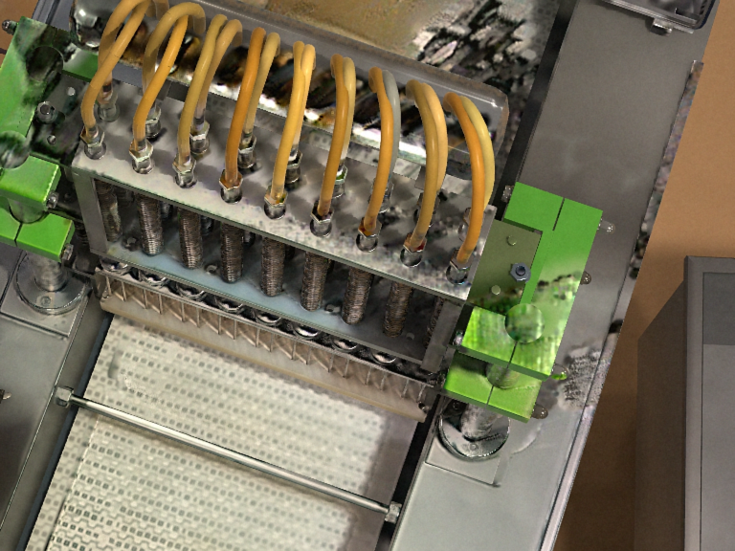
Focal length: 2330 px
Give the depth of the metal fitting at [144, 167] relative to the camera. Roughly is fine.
2.1 m
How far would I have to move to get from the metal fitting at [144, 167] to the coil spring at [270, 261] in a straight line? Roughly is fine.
0.2 m
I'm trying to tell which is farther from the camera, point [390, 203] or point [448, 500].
point [448, 500]
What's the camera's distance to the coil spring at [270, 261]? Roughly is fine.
2.3 m
